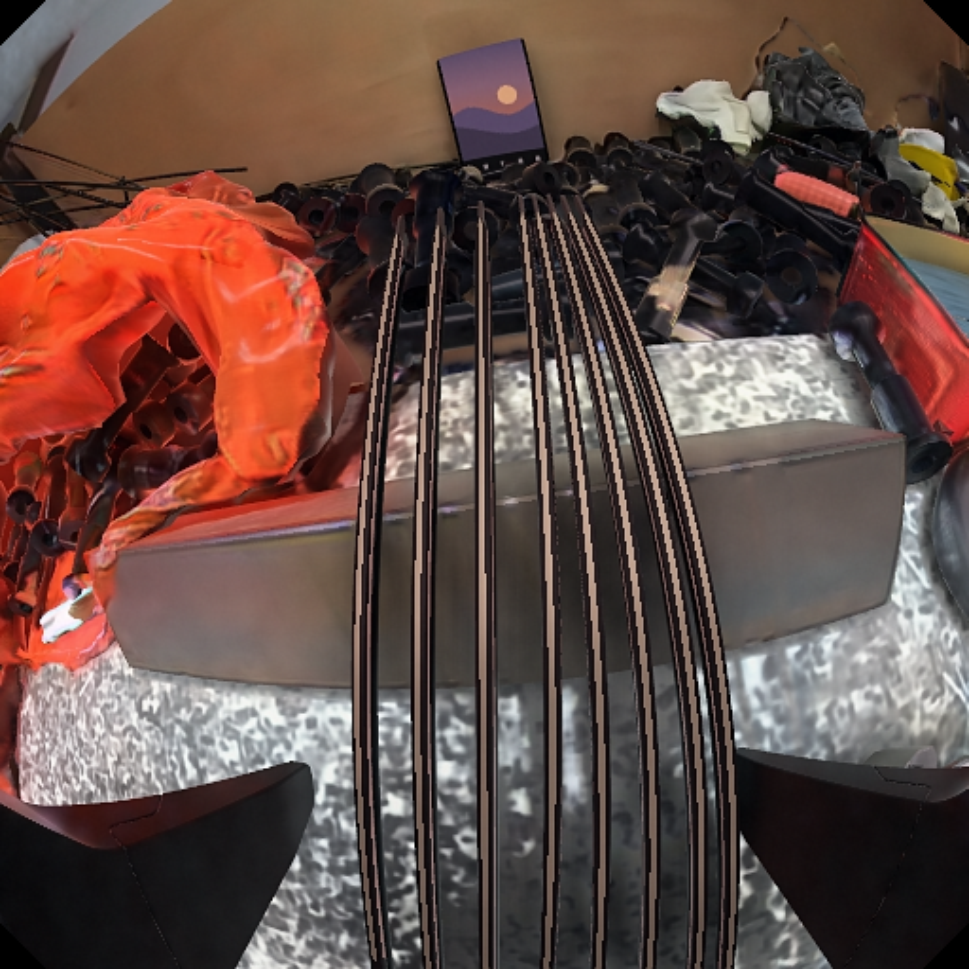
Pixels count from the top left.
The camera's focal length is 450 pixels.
Estimate how far the spot at pixel (776, 625) sits to the left or right of the gripper tips. A rough figure will do. Use a full sentence.
Measured sideways from the fingers, the position of the spot at pixel (776, 625) is 3 inches to the right.
Estimate how far the spot at pixel (311, 298) sits to the left or right of the gripper tips. A rough figure will do. Use a full sentence.
Measured sideways from the fingers, the position of the spot at pixel (311, 298) is 2 inches to the left.
Estimate how far the spot at pixel (846, 207) sits to the left or right of the gripper tips. A rough figure will do. Use a full sentence.
Measured sideways from the fingers, the position of the spot at pixel (846, 207) is 8 inches to the right.
wrist view, how much up or down to line the jaws with the spot at pixel (846, 207)? A rough figure will do. Use a full sentence.
Looking through the wrist camera, the vertical separation between the gripper's forward line and the spot at pixel (846, 207) is 9 inches up.
What's the z-distance of the spot at pixel (776, 625) from the camera? A rough figure will do. Use a full sentence.
Along the camera's viewing axis, the spot at pixel (776, 625) is 4 inches out.
Would the hand remain short of the spot at pixel (311, 298) following a 2 inches forward move along its axis?
no
Homework: in the wrist camera image, how far above or below the gripper axis is the spot at pixel (776, 625)? A rough figure will do. Use a full sentence.
The TCP, moving up or down in the tool frame to center on the spot at pixel (776, 625), needs to go 1 inch up.
Approach-axis distance from fingertips to the spot at pixel (846, 207), please. A rough figure will do. Use a full sentence.
The gripper's remaining advance to be level with the spot at pixel (846, 207) is 2 inches.
